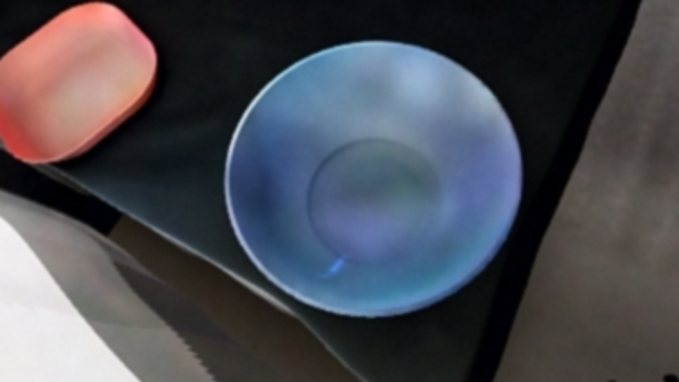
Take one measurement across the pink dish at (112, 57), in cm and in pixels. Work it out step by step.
Real size ≈ 13.4 cm
Opposite edges: (0, 137), (140, 32)
Apparent size = √((140 - 0)² + (137 - 32)²) = 175 px
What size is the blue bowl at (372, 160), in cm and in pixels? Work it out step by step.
Real size ≈ 15.1 cm
Opposite edges: (225, 178), (522, 178)
Apparent size = 522 - 225 = 297 px
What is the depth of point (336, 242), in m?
0.272
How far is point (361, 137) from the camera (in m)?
0.292
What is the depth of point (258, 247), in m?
0.222
